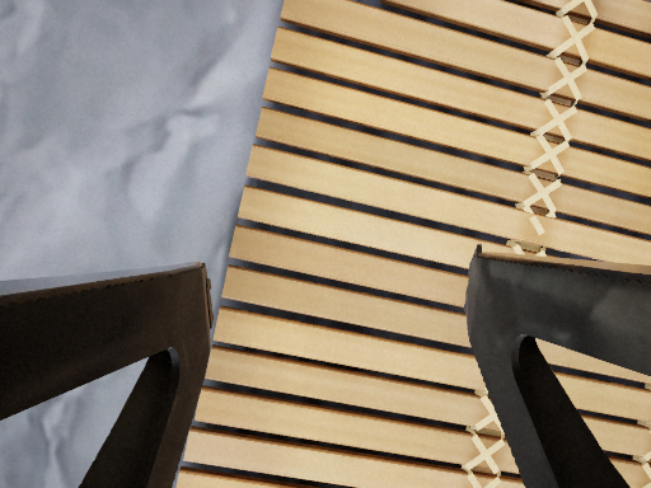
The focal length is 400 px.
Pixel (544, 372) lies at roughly 6 cm from the camera.
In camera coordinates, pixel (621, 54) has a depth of 18 cm.
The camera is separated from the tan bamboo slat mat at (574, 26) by 18 cm.
